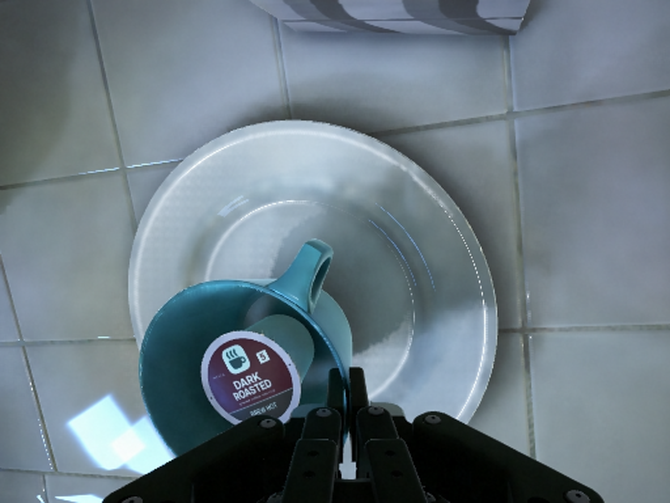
1. how far the spot at (325, 169) from the coffee pod at pixel (255, 360)
Tell me briefly.
3.9 in
2. Work out how far the coffee pod at pixel (255, 360) is from the camera's viewpoint. Tell me briefly.
8.8 in.
3. Compute the depth of the spot at (26, 214) in camera coordinates. Tell me briefly.
Somewhere near 13.2 in.
